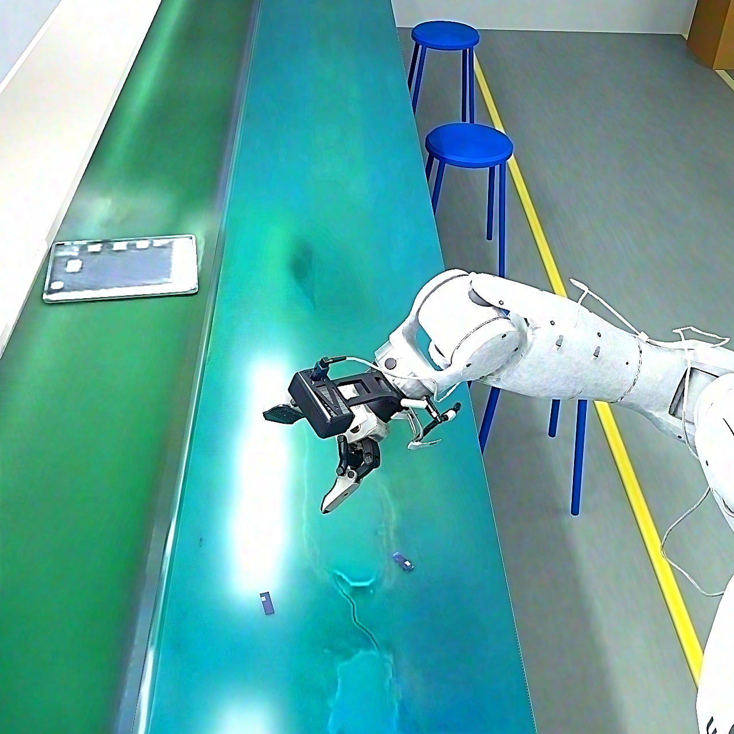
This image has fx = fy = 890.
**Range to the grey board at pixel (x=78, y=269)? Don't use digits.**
six feet

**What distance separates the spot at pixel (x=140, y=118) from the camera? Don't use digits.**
eight feet

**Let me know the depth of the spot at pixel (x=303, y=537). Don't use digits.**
four feet

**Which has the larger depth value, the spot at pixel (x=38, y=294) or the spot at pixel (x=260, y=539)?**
the spot at pixel (x=38, y=294)

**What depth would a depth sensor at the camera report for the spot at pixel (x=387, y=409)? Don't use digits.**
three feet

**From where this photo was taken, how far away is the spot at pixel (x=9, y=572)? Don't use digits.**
four feet

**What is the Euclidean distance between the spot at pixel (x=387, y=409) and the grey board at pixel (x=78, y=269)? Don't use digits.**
four feet

